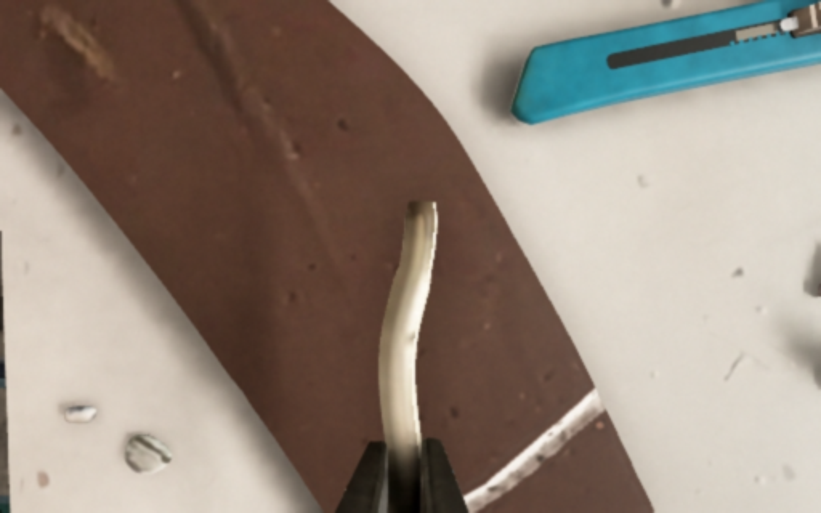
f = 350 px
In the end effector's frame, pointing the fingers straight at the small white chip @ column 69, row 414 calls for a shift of 0.126m to the left and 0.022m down.
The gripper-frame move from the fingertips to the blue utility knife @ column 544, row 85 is 0.047m to the right, 0.091m up and 0.069m forward.
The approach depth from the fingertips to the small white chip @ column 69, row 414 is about 0.033m.
